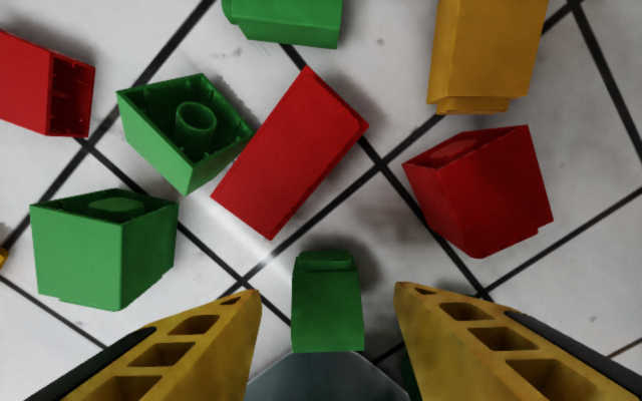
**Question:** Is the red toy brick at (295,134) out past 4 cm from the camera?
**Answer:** Yes

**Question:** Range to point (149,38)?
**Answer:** 8.6 cm

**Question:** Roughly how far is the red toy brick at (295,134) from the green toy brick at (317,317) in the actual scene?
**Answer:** 7.7 cm

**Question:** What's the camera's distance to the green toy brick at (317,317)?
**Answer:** 8.9 cm

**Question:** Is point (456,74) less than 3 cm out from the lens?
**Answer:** No

